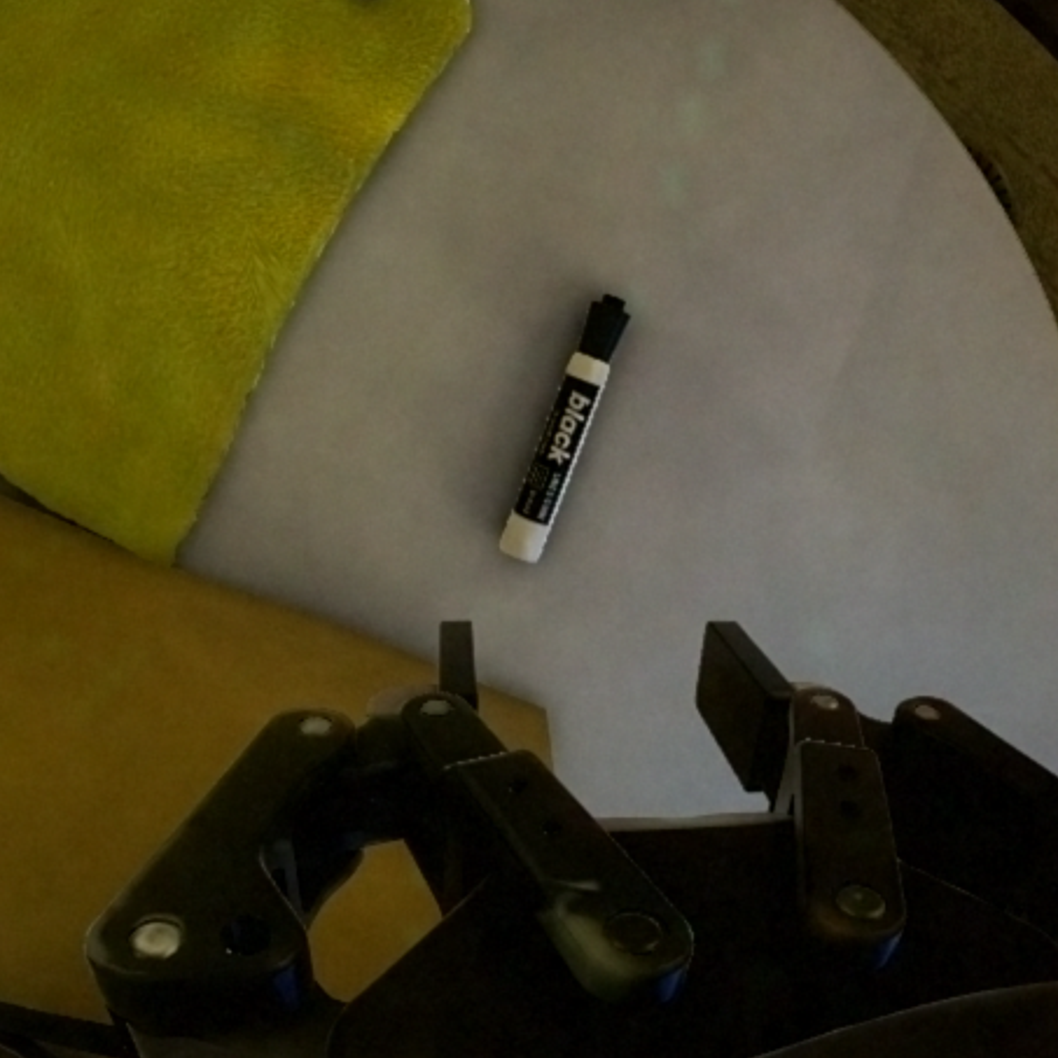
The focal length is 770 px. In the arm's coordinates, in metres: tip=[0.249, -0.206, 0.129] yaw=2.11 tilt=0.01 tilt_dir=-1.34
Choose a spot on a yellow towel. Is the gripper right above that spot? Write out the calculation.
Yellow towel: at (80, 52)
Where the gripper would land: (526, 492)
Offset right in the image ≈ -0.203 m
Offset up in the image ≈ 0.214 m
Image right, in the arm's axes = (cos(yaw), sin(yaw)) = (cos(2.11), sin(2.11)) = (-0.513, 0.858)
Image up, in the arm's axes = (-sin(yaw), cos(yaw)) = (-0.858, -0.513)
Move = offset right × image right + offset up × image up = -0.203 × (-0.513, 0.858) + 0.214 × (-0.858, -0.513) = (-0.079, -0.284) m
New position = tip + move = (0.249, -0.206) + (-0.079, -0.284) = (0.170, -0.490) m
Distance to move = √((-0.079)² + (-0.284)²) = 0.295 m
Lined up (within 0.02 m)? 0.295 ≥ 0.02, so no
